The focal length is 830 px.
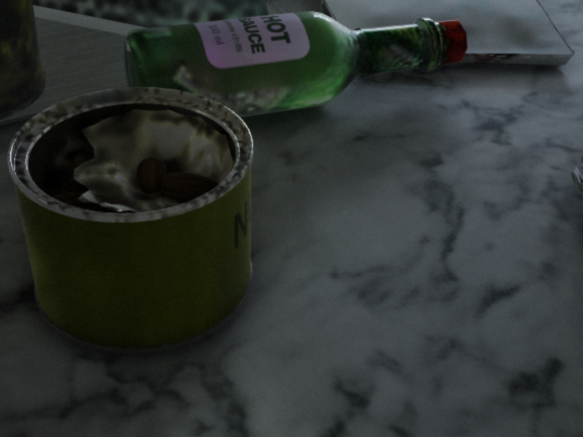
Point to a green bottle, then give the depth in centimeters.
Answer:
[165, 56], 38.8 centimeters

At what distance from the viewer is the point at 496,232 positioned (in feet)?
1.187

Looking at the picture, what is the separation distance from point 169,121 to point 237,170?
0.051 meters

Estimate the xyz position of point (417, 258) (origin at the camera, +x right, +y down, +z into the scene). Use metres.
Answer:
(0.053, 0.017, 0.346)

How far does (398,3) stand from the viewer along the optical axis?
0.518 m

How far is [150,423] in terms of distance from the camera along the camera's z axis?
10.79 inches

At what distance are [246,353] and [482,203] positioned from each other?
0.465ft

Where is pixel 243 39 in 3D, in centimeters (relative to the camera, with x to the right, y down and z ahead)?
(-2.3, -8.6, 40.0)

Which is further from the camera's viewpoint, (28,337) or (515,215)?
(515,215)

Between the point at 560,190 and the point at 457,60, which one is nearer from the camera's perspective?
the point at 560,190

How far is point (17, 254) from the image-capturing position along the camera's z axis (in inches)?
13.37

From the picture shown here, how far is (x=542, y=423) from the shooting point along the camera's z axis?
278 mm

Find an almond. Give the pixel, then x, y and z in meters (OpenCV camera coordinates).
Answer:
(187, 181), at (-0.038, -0.014, 0.308)

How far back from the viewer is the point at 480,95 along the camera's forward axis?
1.513 feet

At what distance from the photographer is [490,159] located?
16.10 inches

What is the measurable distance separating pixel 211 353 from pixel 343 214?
10.0cm

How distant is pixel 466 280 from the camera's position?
335 millimetres

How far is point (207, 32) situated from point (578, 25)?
27.5cm

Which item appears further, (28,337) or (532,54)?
(532,54)
